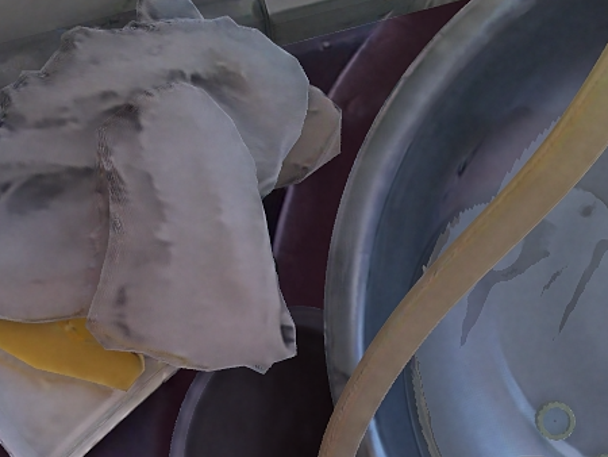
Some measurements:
Give me the range from the camera to the crumpled pale cloth at (165, 145). Answer in a sentence.
From the lens, the crumpled pale cloth at (165, 145) is about 35.7 cm away.

Tell me how much more distant the spot at pixel (481, 180) is than the spot at pixel (368, 394). Answer in a sentence.
Along the optical axis, the spot at pixel (481, 180) is offset behind the spot at pixel (368, 394) by 11.2 cm.

From where this photo was taken, how far away is the tan rubber hose at (368, 388)? Answer in a sentence.
The depth at the tan rubber hose at (368, 388) is 31.2 cm.

Camera-to-spot at pixel (306, 386) range? Answer in a sentence.
The distance between the lens and the spot at pixel (306, 386) is 41.7 cm.

What distance is the spot at pixel (229, 188) from the camera at? Answer in a sentence.
The distance between the lens and the spot at pixel (229, 188) is 34.5 cm.

What's the camera's distance to the spot at pixel (215, 422)? Answer in a sentence.
The spot at pixel (215, 422) appears at a camera distance of 38.3 cm.

What is the depth value of the spot at pixel (84, 298)? Answer in a sentence.
The camera is separated from the spot at pixel (84, 298) by 37.5 cm.

